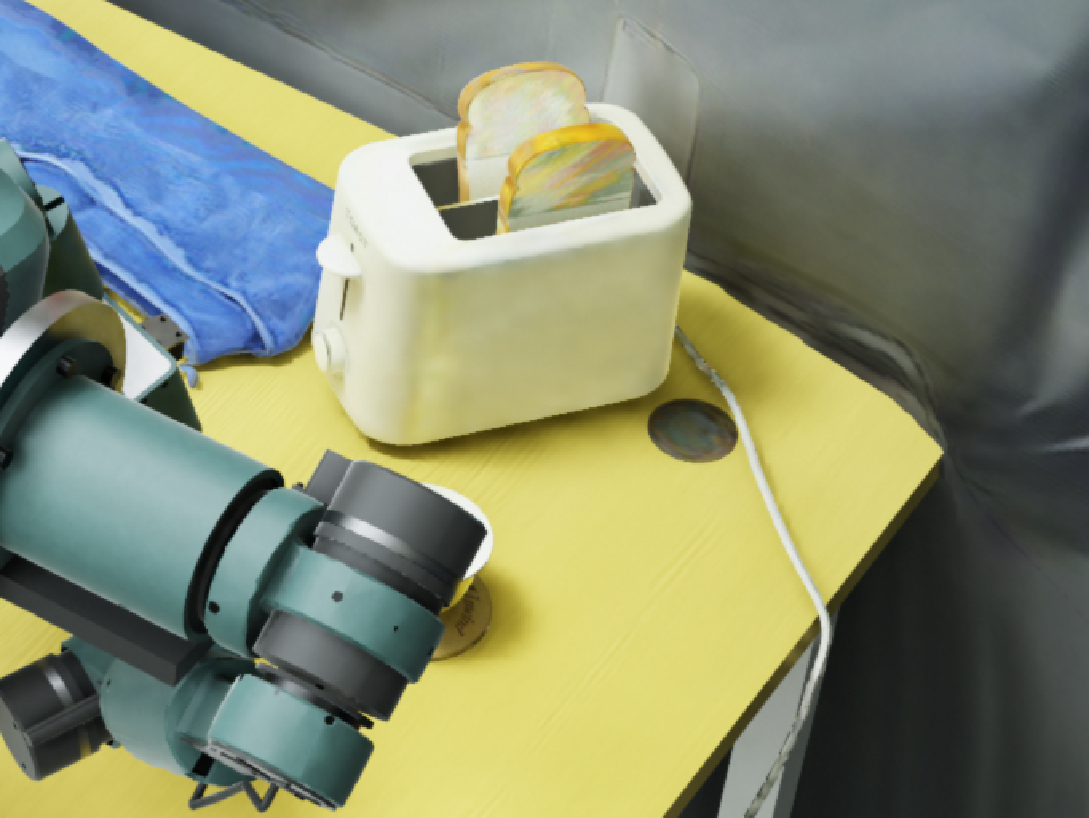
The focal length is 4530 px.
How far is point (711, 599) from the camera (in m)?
2.854
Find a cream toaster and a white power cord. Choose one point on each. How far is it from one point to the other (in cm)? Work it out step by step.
Cream toaster: at (422, 344), depth ≈ 285.2 cm
White power cord: at (794, 737), depth ≈ 285.9 cm
Difference in the image plane ≈ 34.1 cm
Depth difference = 285.9 - 285.2 = 0.7 cm
Distance = √(difference in the image plane² + depth difference²) = √(34.1² + 0.7²) = 34.1 cm
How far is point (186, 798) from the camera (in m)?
2.684
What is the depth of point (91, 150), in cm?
304.4
